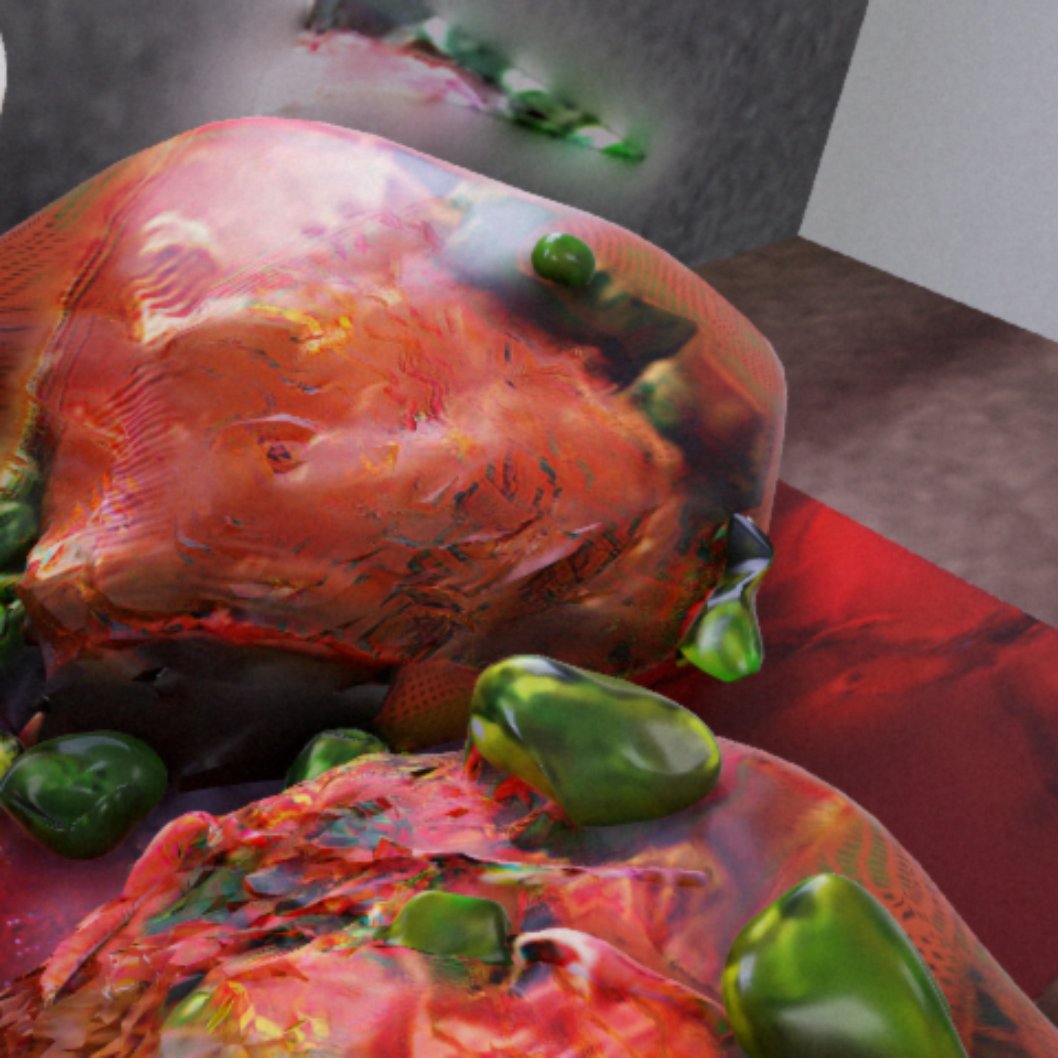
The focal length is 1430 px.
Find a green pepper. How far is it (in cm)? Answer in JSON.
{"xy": [93, 772], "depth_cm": 84.4}
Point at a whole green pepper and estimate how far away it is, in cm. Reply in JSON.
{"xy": [571, 256], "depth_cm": 110.6}
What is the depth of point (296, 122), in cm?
118.9
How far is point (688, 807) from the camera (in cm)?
68.1
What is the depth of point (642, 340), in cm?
111.7
